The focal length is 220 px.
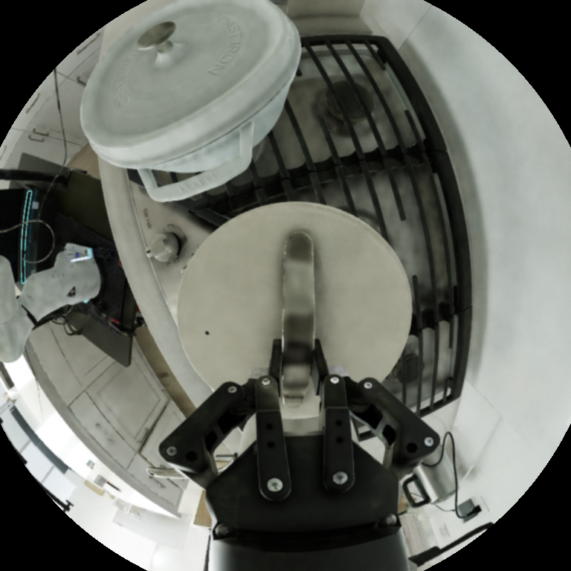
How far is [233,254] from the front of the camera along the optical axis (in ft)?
0.50

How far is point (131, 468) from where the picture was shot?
749 millimetres

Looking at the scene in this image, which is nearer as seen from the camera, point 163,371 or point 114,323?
point 114,323

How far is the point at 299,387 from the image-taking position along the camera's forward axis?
0.507ft

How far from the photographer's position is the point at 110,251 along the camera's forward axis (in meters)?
0.48

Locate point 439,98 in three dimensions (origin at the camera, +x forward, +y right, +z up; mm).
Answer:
(210, 269, 326)

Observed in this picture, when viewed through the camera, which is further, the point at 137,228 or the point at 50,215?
the point at 50,215

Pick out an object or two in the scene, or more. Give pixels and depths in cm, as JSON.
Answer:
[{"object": "steel kettle", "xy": [436, 477], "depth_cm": 35.9}, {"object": "light blue pot", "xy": [227, 157], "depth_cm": 20.3}, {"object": "dutch oven lid", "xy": [233, 71], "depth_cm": 11.2}, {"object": "hob grate", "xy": [418, 105], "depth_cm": 20.8}]

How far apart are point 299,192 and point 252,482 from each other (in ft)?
1.09

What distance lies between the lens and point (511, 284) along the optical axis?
0.22m

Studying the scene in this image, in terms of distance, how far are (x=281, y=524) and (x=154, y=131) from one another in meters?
0.25

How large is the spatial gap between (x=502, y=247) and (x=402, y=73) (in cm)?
32.2

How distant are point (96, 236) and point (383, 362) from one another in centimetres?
77.0

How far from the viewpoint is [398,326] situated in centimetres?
16.6

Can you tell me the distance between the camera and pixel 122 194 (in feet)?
0.94

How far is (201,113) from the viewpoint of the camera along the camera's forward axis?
0.11 meters

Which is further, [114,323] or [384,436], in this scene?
[114,323]

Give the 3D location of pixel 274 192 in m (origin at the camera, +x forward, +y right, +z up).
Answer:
(0.266, -0.014, 0.120)
